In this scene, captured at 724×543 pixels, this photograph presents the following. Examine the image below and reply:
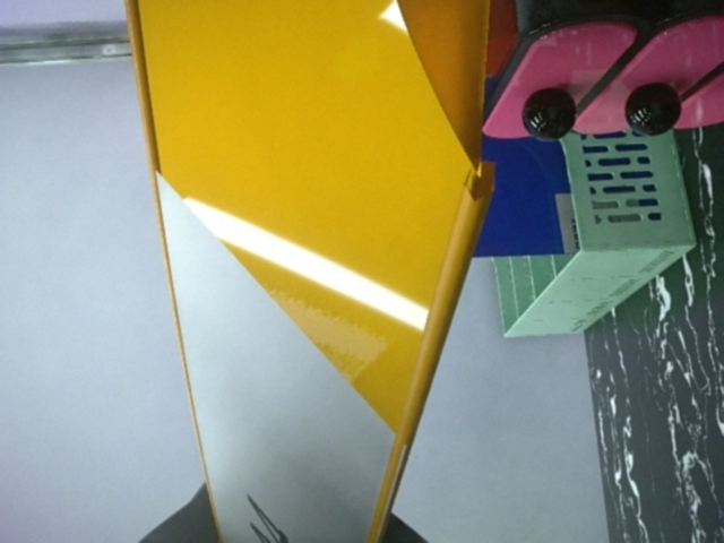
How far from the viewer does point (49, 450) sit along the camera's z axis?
90.6 centimetres

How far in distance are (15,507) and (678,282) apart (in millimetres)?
756

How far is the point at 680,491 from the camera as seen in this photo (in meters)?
0.66

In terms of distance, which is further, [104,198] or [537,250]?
[104,198]

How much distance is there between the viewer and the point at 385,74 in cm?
1.9

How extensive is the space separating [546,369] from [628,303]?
0.666 feet

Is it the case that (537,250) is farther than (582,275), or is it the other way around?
(582,275)

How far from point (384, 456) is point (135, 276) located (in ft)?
3.12

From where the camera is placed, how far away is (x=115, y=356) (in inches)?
36.44

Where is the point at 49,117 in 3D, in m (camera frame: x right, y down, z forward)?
(-0.393, -0.194, 0.974)

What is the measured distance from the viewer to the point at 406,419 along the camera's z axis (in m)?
0.03

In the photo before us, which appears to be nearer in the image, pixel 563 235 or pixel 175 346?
pixel 563 235

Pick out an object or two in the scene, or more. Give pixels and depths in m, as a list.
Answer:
- green file rack [565, 303]: 0.761 m

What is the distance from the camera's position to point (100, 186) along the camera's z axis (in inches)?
37.80

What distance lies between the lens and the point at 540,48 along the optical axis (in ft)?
1.23

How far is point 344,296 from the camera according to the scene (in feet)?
0.09

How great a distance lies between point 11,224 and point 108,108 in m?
0.19

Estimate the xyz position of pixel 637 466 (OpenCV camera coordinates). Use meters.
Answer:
(0.270, 0.191, 0.759)
